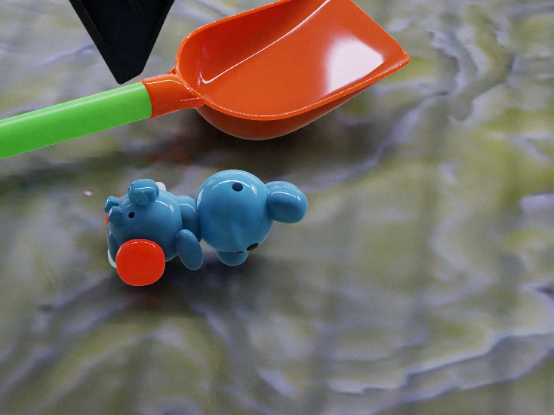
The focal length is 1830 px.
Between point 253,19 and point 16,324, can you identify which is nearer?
point 16,324

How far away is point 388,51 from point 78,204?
187 millimetres

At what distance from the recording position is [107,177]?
92.2 centimetres

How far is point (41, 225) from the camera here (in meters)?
0.887

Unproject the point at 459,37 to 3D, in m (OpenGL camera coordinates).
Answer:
(0.105, 0.098, -1.050)

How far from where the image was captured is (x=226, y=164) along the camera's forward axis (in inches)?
36.85

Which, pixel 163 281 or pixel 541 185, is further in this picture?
pixel 541 185

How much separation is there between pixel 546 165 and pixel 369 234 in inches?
4.49

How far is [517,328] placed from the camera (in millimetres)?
835

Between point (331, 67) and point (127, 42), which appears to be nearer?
point (127, 42)

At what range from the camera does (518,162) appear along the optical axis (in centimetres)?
94.7

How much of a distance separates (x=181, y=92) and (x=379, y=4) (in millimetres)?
188

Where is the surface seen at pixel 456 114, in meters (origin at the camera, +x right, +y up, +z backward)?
(0.096, 0.050, -0.983)

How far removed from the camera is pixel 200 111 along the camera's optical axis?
94.8 centimetres

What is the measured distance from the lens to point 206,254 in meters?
0.873

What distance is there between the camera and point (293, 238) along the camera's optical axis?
0.886 metres

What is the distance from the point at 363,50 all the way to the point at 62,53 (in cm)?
17.3

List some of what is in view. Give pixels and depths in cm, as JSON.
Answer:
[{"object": "blue toy rabbit", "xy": [136, 253], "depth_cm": 83.1}]
